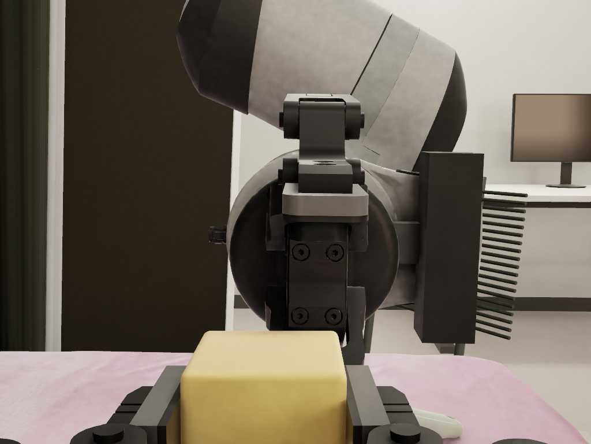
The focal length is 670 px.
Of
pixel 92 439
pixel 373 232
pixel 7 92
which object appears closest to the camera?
pixel 92 439

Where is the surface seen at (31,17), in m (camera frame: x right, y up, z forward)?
(-0.511, 0.395, 1.302)

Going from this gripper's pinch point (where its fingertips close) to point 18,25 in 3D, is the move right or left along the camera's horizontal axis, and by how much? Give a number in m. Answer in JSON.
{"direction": "left", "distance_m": 0.505}

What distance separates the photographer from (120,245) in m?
1.562

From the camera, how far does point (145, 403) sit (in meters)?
0.127

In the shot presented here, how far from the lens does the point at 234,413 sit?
129 mm

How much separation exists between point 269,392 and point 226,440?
1.3cm

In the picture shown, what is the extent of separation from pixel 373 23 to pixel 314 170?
0.780 feet

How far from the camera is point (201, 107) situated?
1.686 metres

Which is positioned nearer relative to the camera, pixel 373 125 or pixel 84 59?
pixel 373 125

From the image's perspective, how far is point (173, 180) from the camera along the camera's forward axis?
5.408 feet

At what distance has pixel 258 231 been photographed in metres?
0.290

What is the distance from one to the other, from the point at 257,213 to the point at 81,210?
1278mm

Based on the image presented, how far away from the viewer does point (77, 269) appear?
1.491 meters

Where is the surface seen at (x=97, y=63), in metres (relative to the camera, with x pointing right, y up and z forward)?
(-0.434, 0.346, 1.475)

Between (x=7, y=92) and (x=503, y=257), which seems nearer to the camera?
(x=7, y=92)

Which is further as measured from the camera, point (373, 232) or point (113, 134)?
point (113, 134)

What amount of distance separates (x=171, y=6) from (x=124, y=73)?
0.208 m

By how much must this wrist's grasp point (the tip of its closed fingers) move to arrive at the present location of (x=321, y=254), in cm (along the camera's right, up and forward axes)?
(1.5, 3.2, 8.8)

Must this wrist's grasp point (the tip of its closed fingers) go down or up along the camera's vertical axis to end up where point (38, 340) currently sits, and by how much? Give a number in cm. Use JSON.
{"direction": "down", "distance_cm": 20.5}

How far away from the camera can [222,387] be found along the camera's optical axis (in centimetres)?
12.8

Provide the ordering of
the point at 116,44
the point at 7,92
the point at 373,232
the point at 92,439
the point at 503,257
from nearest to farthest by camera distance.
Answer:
the point at 92,439 → the point at 373,232 → the point at 7,92 → the point at 503,257 → the point at 116,44

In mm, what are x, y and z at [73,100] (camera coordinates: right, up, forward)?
(-477, 261, 1443)

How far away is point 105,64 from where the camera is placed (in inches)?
58.58

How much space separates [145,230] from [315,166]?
147.6 centimetres

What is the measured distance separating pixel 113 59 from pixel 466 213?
1.333 metres

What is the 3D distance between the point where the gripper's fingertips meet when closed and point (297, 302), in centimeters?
9.2
